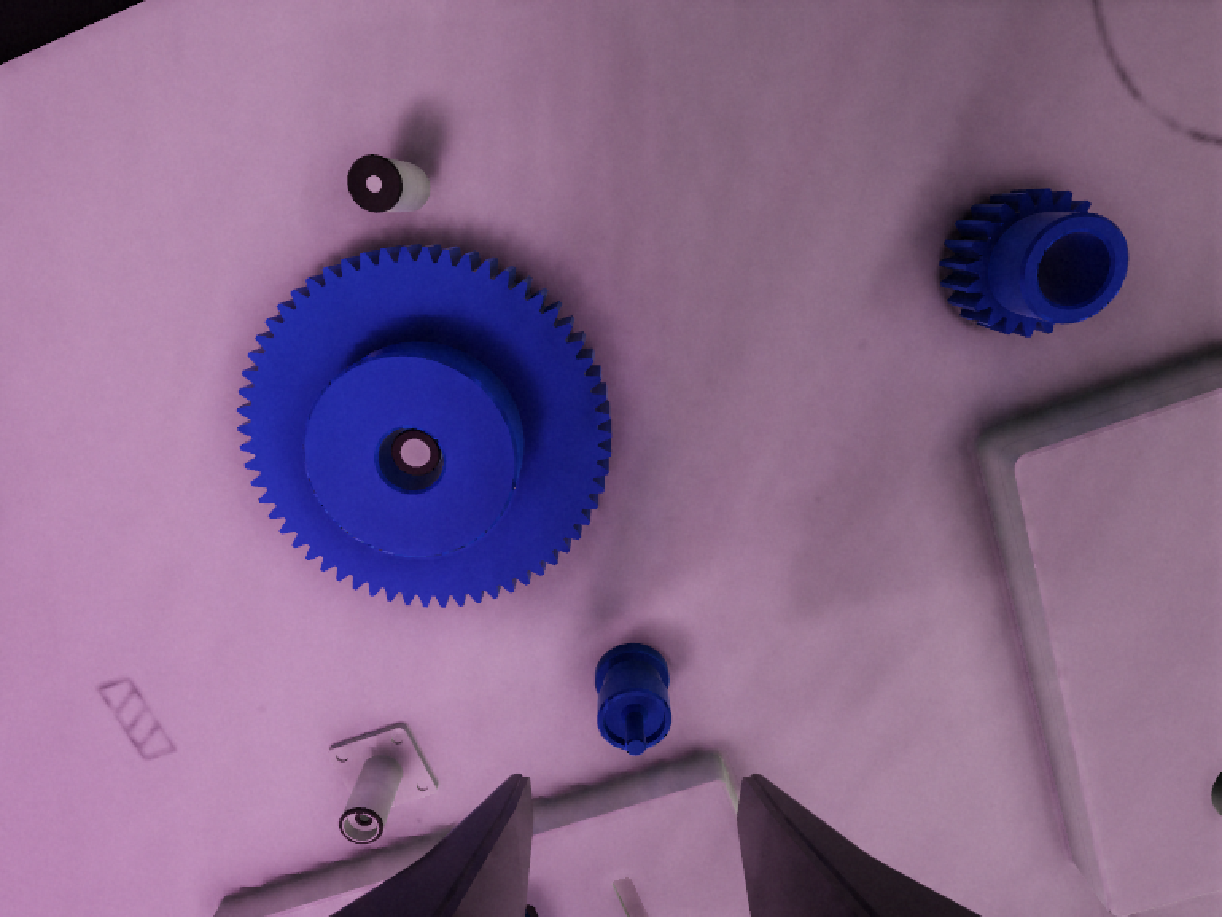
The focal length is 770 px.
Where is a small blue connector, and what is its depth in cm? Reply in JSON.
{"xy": [629, 707], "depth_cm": 14.1}
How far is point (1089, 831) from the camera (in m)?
0.151
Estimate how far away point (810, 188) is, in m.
0.126
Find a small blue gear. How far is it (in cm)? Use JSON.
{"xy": [1014, 261], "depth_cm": 11.3}
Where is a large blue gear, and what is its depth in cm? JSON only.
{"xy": [319, 413], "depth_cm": 11.7}
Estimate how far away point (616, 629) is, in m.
0.151
